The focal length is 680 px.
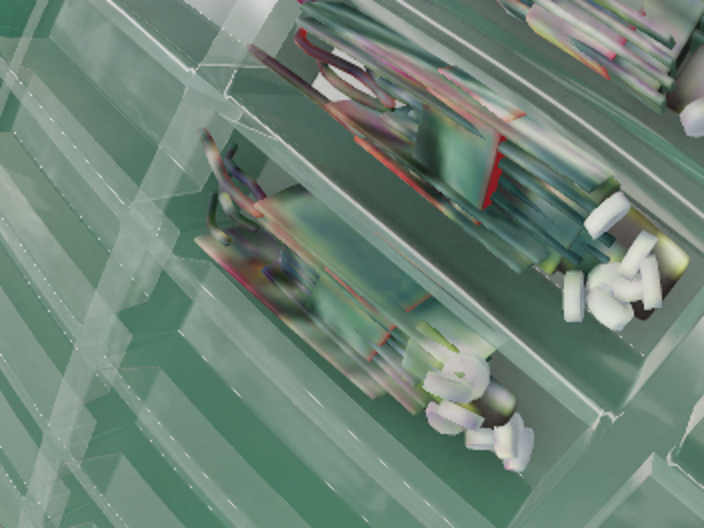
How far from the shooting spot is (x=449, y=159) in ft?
0.349

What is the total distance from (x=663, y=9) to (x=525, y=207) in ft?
0.127

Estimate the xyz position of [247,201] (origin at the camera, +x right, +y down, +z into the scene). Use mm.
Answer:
(-19, -11, 121)

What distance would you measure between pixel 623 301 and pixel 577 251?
0.011 m

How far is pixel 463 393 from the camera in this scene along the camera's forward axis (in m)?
0.099

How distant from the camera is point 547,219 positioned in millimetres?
102

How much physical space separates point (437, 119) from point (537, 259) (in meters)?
0.027

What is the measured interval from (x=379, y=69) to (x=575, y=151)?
3.4cm

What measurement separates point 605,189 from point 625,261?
12 mm

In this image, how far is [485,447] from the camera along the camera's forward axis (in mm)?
110

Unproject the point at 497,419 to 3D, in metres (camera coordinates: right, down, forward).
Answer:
(0.023, 0.025, 0.105)

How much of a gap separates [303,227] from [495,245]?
0.033 metres

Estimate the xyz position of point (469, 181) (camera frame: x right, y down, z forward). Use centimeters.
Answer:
(1.8, -1.3, 10.5)

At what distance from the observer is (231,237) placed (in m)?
0.132

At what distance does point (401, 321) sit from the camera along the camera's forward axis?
10.7cm

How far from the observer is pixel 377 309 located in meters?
0.108

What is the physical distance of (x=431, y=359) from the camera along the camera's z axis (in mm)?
106

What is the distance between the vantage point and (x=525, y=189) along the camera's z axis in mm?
104
